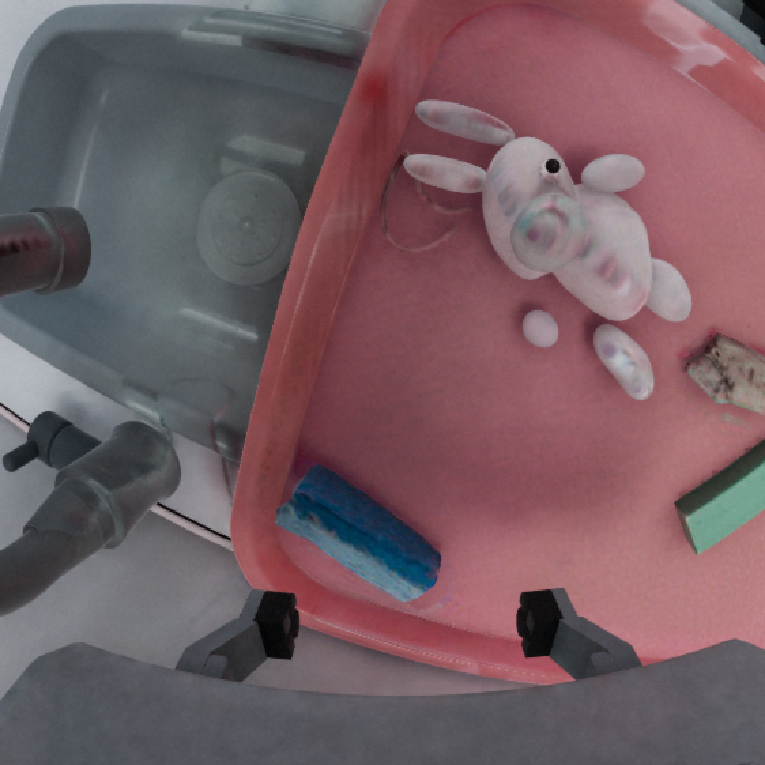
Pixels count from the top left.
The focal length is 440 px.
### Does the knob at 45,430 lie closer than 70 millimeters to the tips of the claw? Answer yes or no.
No

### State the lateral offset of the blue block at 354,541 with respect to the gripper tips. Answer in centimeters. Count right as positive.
-2.0

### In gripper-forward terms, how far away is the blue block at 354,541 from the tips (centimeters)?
2.9

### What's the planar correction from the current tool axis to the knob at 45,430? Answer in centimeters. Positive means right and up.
(-17.0, 4.5)

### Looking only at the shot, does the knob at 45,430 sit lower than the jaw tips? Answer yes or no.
No

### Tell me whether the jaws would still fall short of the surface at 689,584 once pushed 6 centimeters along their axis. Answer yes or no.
No

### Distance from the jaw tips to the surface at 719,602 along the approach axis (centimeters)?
3.8

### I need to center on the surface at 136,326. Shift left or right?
left

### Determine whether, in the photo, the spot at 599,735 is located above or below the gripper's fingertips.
Below

